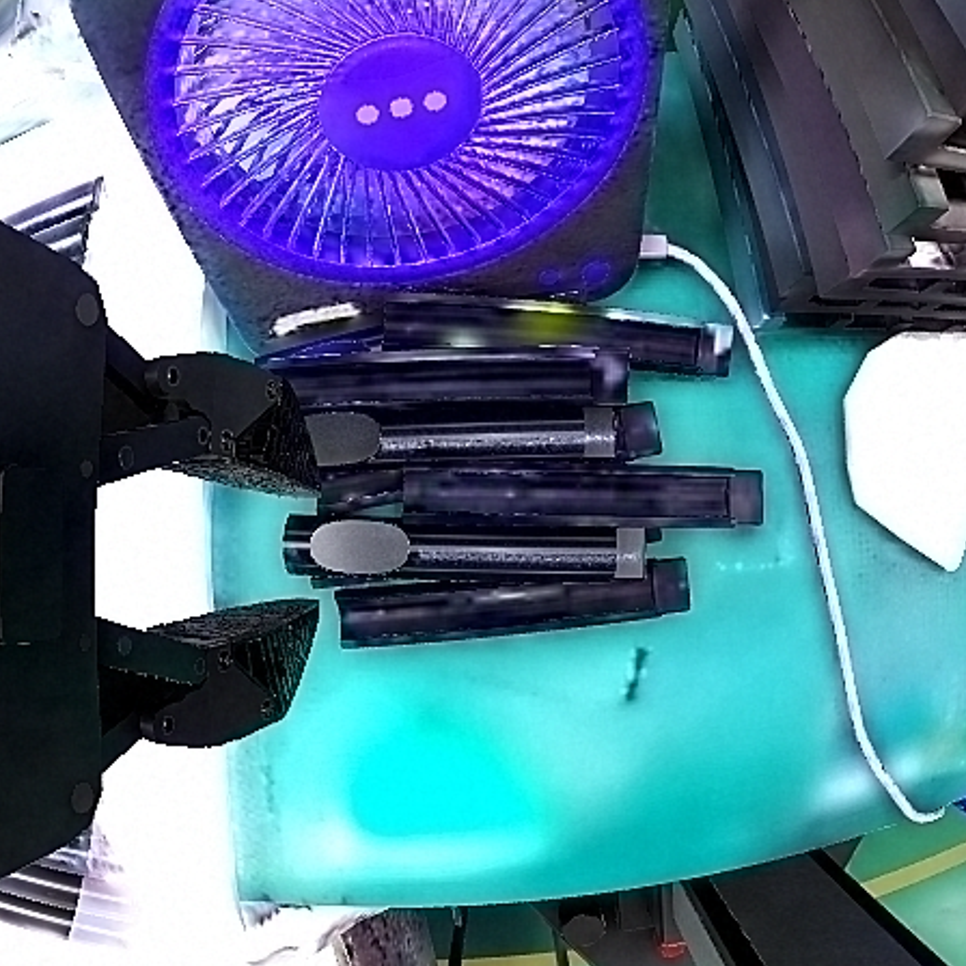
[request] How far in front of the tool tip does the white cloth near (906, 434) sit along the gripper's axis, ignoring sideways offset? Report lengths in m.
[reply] Approximately 0.049m.
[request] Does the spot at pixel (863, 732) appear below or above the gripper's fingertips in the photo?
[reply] Below.
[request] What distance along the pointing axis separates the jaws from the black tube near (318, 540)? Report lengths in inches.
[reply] Approximately 0.4in.
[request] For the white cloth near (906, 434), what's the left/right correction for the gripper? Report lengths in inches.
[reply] Right by 9.0in.
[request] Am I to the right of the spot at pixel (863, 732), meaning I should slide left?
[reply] No.
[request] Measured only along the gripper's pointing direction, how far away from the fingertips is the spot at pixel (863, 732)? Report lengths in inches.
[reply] Approximately 2.2in.
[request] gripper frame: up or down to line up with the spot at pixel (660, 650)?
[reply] Down.
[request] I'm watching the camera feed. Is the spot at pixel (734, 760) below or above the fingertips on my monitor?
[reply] Below.
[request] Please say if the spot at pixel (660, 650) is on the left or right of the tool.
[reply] Right.
